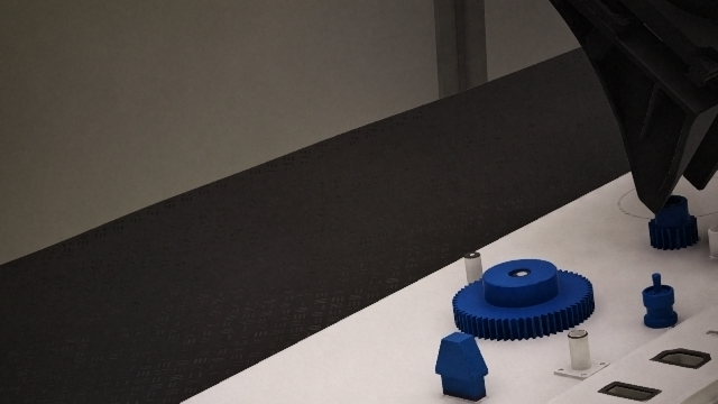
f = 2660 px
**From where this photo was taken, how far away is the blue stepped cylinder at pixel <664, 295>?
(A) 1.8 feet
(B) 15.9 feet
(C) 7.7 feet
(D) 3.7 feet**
D

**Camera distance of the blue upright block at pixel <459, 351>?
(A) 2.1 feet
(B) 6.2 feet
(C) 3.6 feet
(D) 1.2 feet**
C

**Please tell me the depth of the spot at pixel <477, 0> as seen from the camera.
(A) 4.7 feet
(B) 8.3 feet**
B

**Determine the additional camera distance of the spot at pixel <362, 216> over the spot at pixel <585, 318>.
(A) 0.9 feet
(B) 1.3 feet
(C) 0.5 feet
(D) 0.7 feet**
D

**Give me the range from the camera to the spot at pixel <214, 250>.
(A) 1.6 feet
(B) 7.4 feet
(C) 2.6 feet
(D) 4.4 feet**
D

